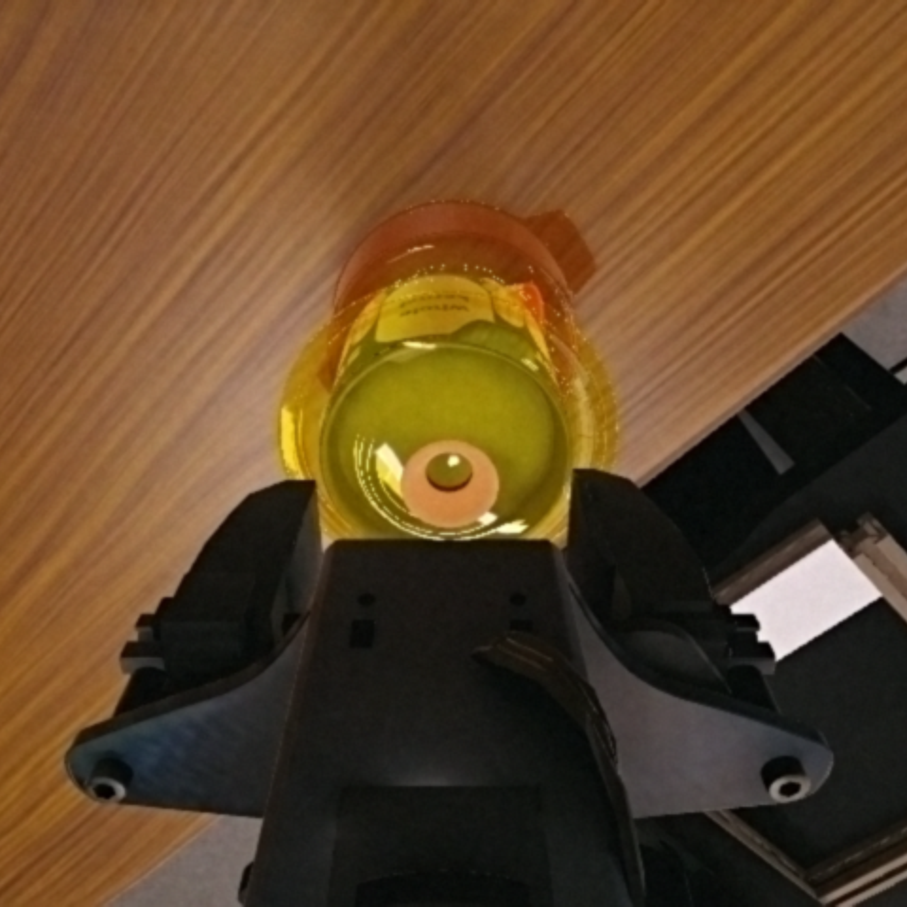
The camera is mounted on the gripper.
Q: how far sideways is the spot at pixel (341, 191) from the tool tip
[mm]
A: left 34 millimeters
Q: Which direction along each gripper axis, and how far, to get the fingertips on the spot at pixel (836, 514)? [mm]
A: right 181 millimeters, then down 111 millimeters, then forward 178 millimeters
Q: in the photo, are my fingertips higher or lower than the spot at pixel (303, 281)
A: lower
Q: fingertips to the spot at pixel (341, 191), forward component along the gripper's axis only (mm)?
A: 136 millimeters
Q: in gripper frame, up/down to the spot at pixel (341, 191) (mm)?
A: up 41 millimeters
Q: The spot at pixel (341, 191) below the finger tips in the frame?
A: no
